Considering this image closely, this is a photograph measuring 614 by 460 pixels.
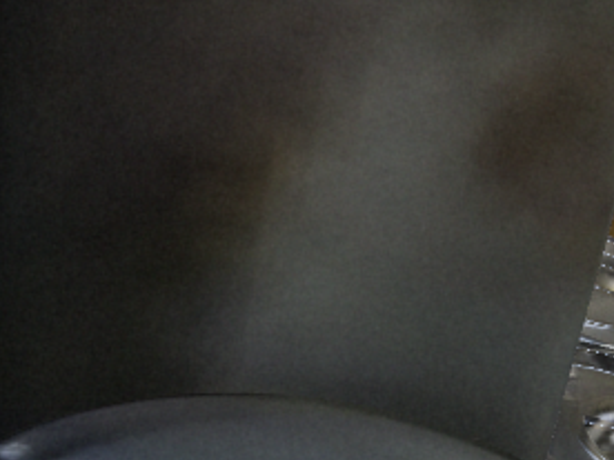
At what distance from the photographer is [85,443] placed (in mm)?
230

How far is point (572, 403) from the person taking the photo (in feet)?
1.62

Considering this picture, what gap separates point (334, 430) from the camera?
25.0 centimetres

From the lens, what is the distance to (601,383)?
0.52 meters

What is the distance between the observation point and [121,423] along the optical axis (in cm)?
23.9

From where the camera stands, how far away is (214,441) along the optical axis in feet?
0.78

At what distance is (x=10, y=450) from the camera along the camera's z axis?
0.22 metres

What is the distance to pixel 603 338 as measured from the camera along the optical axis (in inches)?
23.59

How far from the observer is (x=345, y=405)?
0.26 meters
